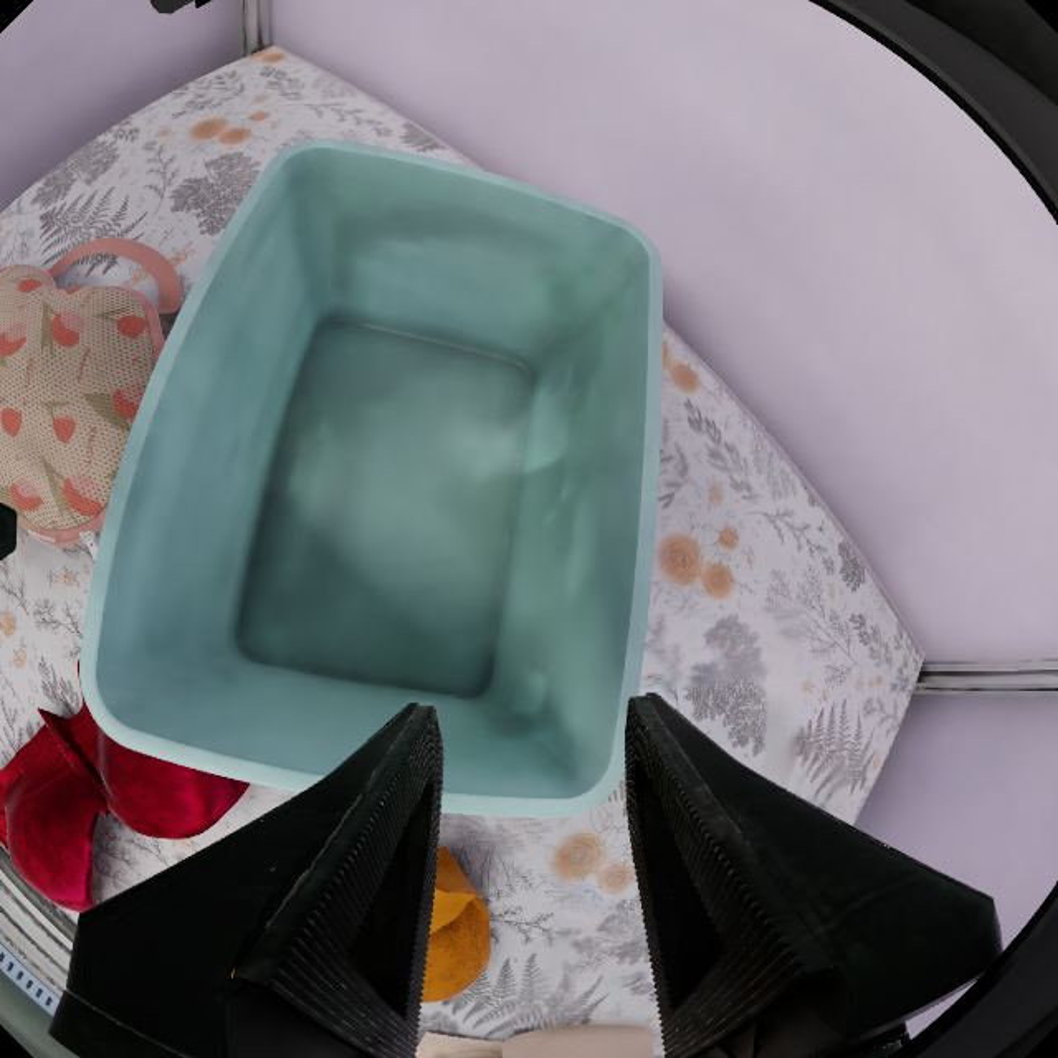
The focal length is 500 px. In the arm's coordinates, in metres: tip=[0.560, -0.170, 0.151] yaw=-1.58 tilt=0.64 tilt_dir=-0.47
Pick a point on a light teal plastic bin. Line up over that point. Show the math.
Light teal plastic bin: pixel (399, 339)
Where the gripper would land: (423, 653)
Gap right in the picture ≈ -0.024 m
Gap up in the picture ≈ 0.216 m
Picture right, in the arm's axes = (cos(yaw), sin(yaw)) = (cos(-1.58), sin(-1.58)) = (-0.009, -1.000)
Picture up, in the arm's axes = (-sin(yaw), cos(yaw)) = (1.000, -0.009)
Move = gap right × picture right + gap up × picture up = -0.024 × (-0.009, -1.000) + 0.216 × (1.000, -0.009) = (0.216, 0.022) m
Target = tip + move = (0.560, -0.170) + (0.216, 0.022) = (0.776, -0.148) m
Length of the move = √(0.216² + 0.022²) = 0.217 m
Lined up before moving (within 0.02 m)? 0.217 ≥ 0.02, so no
